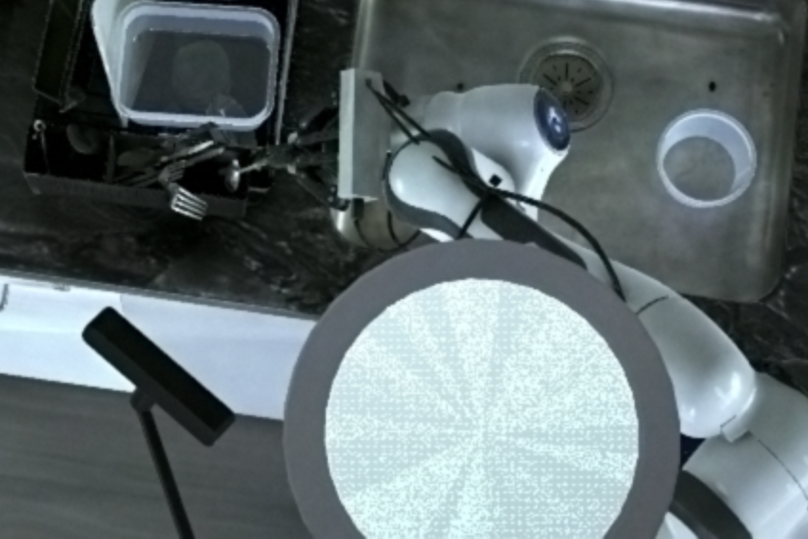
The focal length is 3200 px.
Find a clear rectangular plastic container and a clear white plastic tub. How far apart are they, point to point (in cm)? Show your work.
Clear rectangular plastic container: pixel (202, 79), depth ≈ 359.4 cm
Clear white plastic tub: pixel (746, 149), depth ≈ 379.9 cm
Gap in the image plane ≈ 64.6 cm
Depth gap = 379.9 - 359.4 = 20.5 cm
Distance = sqrt(gap in the image plane^2 + depth gap^2) = sqrt(64.6^2 + 20.5^2) = 67.8 cm
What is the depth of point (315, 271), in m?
3.667
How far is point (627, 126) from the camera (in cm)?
386.6
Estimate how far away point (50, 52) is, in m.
3.506
